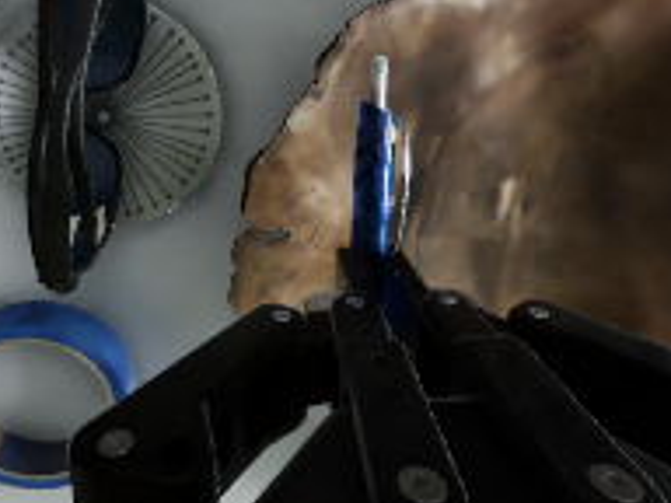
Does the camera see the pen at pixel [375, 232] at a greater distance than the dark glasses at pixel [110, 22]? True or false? False.
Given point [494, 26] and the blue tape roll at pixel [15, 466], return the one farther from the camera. Probably the blue tape roll at pixel [15, 466].
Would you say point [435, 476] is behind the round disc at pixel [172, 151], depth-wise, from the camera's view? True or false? False.
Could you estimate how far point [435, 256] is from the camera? The camera is 0.271 m from point [435, 256].
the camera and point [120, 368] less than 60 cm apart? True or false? True.
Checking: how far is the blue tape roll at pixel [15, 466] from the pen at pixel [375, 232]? Somewhere around 0.230 m.
